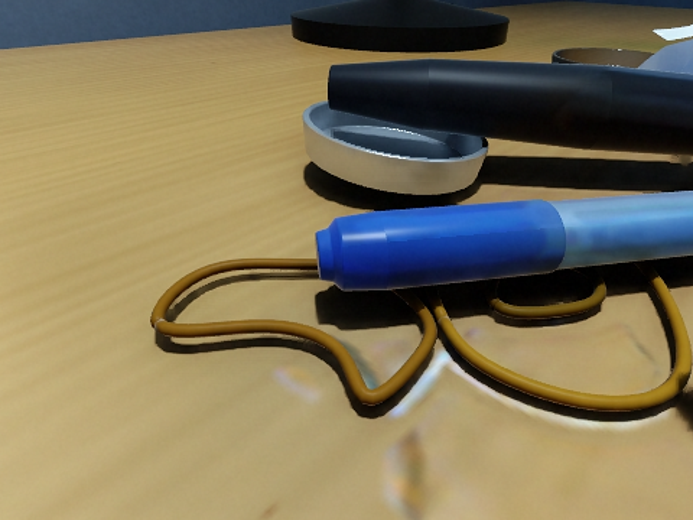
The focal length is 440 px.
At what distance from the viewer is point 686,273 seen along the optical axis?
0.07 meters

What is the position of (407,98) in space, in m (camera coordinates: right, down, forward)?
(0.012, -0.032, 0.086)

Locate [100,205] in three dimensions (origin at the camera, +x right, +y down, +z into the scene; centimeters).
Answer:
(-4.6, -1.0, 8.9)

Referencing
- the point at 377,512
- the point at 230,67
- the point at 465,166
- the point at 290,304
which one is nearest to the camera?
the point at 377,512

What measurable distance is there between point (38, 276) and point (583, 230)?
0.08 meters

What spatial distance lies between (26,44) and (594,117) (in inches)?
11.77

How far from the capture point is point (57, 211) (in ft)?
0.29

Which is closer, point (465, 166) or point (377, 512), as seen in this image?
point (377, 512)

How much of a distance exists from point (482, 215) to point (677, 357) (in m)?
0.03

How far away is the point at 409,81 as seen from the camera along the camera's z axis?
86 millimetres

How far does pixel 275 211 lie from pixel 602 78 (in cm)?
6.8

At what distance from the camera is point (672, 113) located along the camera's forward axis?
79mm

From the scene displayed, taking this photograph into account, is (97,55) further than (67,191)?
Yes

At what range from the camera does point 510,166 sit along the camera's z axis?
10.2cm

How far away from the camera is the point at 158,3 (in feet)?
0.96

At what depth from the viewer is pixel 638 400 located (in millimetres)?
43

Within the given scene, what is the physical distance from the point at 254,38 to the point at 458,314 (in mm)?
270

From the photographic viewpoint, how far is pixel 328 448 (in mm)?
43

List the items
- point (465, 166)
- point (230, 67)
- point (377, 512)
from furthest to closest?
point (230, 67)
point (465, 166)
point (377, 512)

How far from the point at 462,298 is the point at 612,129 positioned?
0.05 metres

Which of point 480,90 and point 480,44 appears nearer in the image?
point 480,90

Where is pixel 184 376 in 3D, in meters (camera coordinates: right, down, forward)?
(-0.018, 0.013, 0.052)

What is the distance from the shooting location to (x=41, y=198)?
92mm
